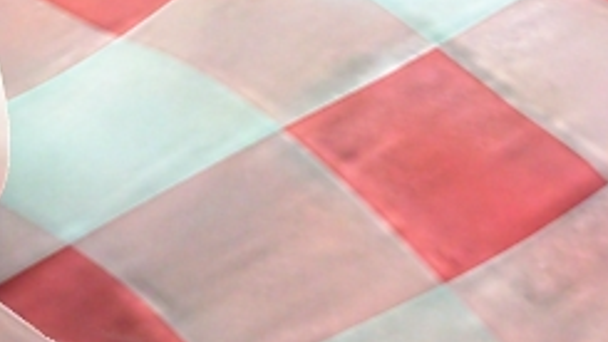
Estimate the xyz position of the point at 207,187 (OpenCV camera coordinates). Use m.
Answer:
(-0.013, 0.002, 0.188)

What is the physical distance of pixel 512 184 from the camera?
0.201m

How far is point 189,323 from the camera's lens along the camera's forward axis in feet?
0.546

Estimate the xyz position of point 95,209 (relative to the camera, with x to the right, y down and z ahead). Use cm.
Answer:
(-2.7, 0.5, 18.4)

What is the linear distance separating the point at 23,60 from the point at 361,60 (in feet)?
0.177

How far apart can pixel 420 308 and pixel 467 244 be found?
0.016 m

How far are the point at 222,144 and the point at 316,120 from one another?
15 millimetres

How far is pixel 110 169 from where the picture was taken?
191mm

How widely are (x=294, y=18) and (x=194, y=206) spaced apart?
0.049m

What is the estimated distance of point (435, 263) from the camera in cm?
18.5

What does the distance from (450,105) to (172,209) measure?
0.050 m

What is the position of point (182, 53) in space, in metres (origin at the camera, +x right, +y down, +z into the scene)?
(-0.019, -0.018, 0.215)

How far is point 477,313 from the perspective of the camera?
0.588 feet

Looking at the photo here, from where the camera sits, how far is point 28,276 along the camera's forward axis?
0.173 metres

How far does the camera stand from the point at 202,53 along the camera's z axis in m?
0.214

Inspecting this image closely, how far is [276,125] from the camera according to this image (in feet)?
0.657

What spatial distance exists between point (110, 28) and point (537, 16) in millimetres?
71

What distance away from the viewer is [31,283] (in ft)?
0.562
